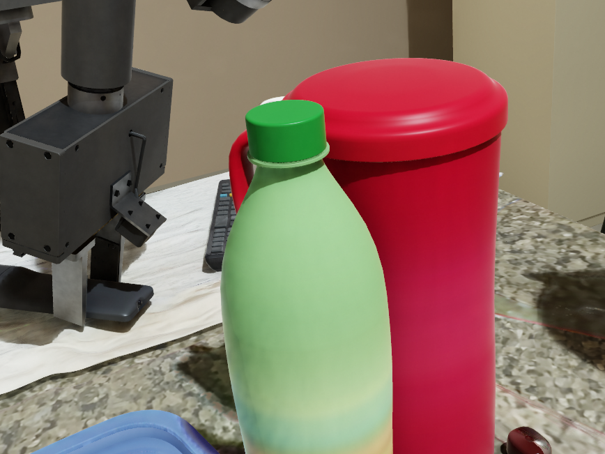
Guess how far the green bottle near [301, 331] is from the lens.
31.5 cm
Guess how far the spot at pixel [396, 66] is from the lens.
41.0 cm
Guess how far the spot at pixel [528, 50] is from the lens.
216.0 cm
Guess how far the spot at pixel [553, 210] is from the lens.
227.4 cm
